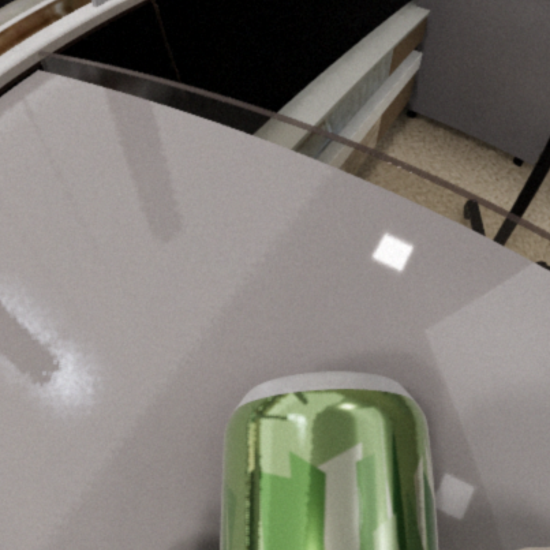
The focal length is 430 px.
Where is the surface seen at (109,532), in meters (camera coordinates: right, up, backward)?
(-0.065, -0.100, -0.140)

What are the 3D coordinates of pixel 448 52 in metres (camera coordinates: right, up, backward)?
(0.621, 0.802, -1.335)

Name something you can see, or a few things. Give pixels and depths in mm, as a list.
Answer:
- green soda can [366,490]: 94 mm

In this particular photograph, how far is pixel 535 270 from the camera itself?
0.681 ft

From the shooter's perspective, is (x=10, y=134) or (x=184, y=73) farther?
(x=184, y=73)

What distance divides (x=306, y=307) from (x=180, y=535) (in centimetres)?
11.2

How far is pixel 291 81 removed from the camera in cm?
85.5

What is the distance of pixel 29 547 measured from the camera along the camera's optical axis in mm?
133

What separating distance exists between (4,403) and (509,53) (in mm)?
1609

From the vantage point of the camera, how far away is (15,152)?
0.879 ft

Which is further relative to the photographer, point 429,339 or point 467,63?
point 467,63

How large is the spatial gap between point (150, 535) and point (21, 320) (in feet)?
0.405

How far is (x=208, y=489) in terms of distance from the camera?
0.152 meters

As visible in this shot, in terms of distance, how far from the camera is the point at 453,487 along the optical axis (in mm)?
149

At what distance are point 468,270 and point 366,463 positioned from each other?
142 mm

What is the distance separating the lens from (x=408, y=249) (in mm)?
215

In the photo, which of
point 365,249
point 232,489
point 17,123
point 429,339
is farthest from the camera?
point 17,123

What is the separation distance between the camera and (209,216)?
8.96 inches
